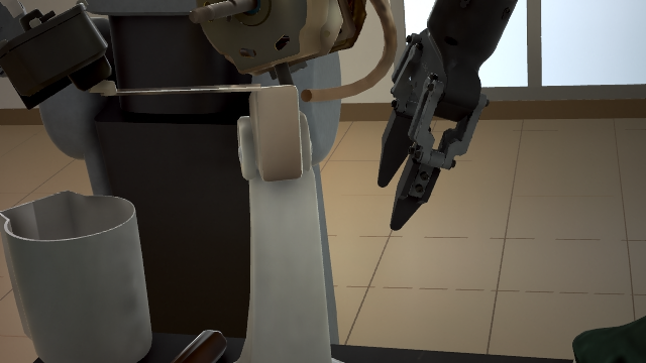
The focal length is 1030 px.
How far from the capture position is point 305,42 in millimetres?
560

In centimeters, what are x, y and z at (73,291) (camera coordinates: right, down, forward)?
(-18.4, 8.1, 75.8)

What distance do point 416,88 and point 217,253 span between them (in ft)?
1.24

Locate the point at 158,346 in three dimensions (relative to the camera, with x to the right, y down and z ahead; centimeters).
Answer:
(-13.3, 13.4, 83.8)

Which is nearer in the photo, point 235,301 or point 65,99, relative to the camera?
point 65,99

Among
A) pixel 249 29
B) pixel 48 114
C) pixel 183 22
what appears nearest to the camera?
pixel 249 29

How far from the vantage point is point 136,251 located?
79.1 cm

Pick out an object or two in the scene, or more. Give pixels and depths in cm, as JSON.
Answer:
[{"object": "white plastic motor housing", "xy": [67, 246], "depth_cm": 74.5}, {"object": "beige sleeved cable", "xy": [338, 92], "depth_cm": 59.5}, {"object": "white fan stand", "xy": [289, 207], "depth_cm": 60.6}]

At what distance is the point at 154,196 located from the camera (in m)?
1.00

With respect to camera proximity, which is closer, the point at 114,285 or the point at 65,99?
the point at 114,285

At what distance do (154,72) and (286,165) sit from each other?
15.50 inches

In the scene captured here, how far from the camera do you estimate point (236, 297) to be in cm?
103.9

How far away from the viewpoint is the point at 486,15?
65.0cm

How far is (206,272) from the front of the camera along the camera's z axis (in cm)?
103.1

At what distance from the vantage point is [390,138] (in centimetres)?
74.9

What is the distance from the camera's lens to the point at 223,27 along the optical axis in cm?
57.3

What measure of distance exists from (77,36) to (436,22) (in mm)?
242

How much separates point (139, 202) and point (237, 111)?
0.458ft
